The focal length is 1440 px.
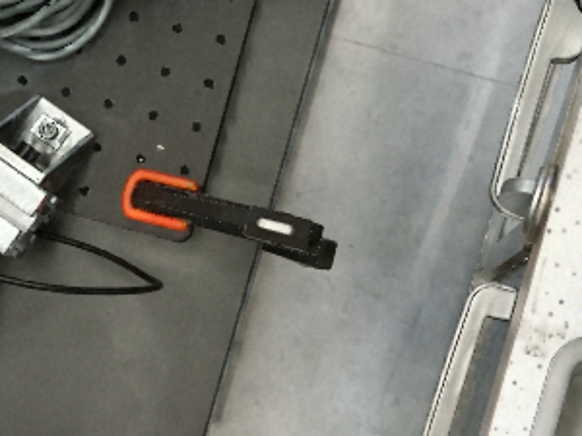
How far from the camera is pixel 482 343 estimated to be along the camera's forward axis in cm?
126.8

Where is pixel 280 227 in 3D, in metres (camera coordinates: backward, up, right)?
(-0.751, -0.005, -0.006)

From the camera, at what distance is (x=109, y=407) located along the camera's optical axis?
795mm

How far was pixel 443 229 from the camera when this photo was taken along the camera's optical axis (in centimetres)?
149.8

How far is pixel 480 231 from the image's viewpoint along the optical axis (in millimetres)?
1496

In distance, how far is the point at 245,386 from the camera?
1496mm

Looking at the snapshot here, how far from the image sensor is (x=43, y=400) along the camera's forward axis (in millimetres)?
798

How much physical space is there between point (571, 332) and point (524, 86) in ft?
0.74

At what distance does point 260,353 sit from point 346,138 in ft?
0.79

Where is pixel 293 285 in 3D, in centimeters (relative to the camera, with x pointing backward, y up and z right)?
(-150.2, -7.1, 0.3)

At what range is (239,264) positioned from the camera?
79.8cm

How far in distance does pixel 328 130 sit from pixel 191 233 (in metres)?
0.73

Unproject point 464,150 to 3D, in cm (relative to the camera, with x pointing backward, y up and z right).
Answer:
(-150.4, 7.1, 18.1)

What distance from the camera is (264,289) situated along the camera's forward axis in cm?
150.4

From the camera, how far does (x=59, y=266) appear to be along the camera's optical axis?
804 millimetres

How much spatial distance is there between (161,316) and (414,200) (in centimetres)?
73.6
